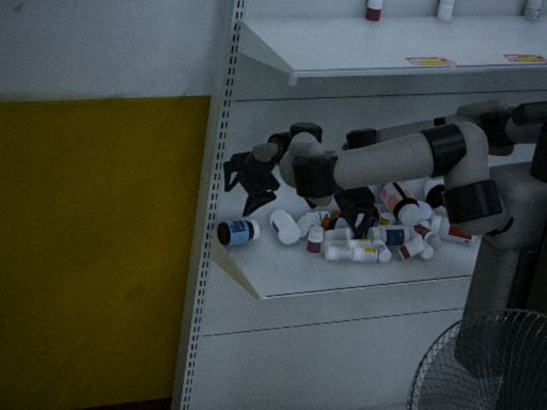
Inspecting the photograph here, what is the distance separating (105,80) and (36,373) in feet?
2.439

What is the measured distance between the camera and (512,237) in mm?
2440

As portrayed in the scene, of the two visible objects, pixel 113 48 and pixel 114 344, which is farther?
pixel 114 344

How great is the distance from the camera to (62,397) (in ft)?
10.593

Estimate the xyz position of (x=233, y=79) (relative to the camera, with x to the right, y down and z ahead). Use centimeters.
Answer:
(-8.5, -26.6, 289.9)

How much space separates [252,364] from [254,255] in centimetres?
42.3

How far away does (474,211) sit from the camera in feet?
7.756

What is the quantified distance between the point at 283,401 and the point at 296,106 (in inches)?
32.18

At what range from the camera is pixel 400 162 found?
2364 millimetres

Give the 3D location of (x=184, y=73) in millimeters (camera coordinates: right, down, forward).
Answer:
(-191, -282, 2924)

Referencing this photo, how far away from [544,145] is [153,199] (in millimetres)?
986

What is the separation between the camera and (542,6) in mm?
3118

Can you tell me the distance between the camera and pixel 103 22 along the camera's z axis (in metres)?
2.794

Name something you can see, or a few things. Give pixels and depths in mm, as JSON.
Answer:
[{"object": "white bottle", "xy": [286, 233], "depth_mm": 3033}, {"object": "pink label bottle", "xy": [409, 211], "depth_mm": 3089}]

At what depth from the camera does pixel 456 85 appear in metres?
3.134

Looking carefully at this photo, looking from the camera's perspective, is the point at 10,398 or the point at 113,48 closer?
the point at 113,48

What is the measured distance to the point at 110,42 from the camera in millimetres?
2822
